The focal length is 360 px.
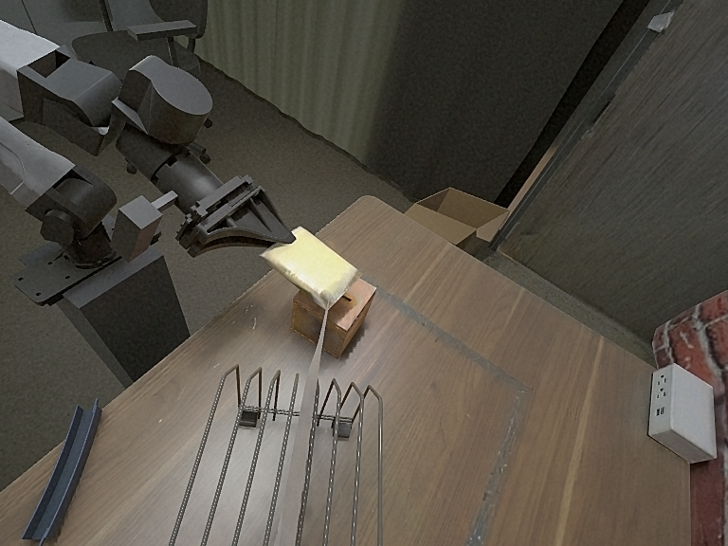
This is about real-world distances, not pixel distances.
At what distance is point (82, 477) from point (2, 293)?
1443 millimetres

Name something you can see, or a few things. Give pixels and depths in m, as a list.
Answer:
- dark wire file holder (243, 415): 0.461 m
- thin flat sheet (299, 449): 0.370 m
- dark curved strip (45, 513): 0.375 m
- white power outlet box (686, 423): 0.561 m

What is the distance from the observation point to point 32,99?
343mm

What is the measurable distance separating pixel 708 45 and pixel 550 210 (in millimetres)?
780

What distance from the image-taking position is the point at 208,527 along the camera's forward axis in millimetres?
236

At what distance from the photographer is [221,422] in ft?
1.53

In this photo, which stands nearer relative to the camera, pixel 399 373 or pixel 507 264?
pixel 399 373

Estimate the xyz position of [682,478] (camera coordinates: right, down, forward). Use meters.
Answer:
(0.491, 0.316, 0.555)

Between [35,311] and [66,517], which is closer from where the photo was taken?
[66,517]

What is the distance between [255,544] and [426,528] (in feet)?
0.66

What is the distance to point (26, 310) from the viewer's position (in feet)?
4.43

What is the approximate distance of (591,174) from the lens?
1.60 meters

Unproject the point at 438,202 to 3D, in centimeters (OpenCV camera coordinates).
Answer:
(37.3, -35.4, 180.8)

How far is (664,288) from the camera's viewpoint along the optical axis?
5.507ft

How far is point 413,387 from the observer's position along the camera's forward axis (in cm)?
55.4

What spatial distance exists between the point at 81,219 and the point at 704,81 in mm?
1819

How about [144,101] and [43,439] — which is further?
[43,439]

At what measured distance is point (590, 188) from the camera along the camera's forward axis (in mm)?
1636
